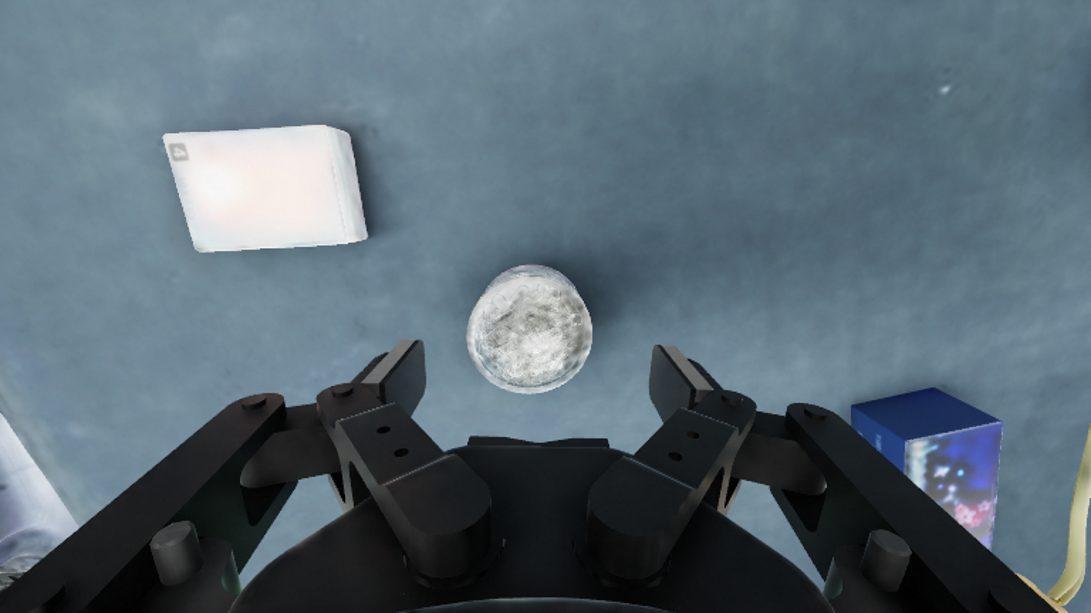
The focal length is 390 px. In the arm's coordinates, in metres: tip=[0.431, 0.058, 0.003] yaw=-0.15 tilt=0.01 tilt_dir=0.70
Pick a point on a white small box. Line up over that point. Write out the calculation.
White small box: pixel (250, 200)
Going straight down, the gripper lands at: (538, 329)
Gap right in the picture ≈ -0.134 m
Gap up in the picture ≈ 0.056 m
Picture right, in the arm's axes = (cos(yaw), sin(yaw)) = (cos(-0.15), sin(-0.15)) = (0.989, -0.149)
Picture up, in the arm's axes = (-sin(yaw), cos(yaw)) = (0.149, 0.989)
Move = gap right · picture right + gap up · picture up = -0.134 · (0.989, -0.149) + 0.056 · (0.149, 0.989) = (-0.124, 0.075) m
Goal = tip + move = (0.431, 0.058) + (-0.124, 0.075) = (0.307, 0.133) m
Length of the move = √((-0.124)² + 0.075²) = 0.145 m
Lined up to begin with (within 0.02 m)? 0.145 ≥ 0.02, so no
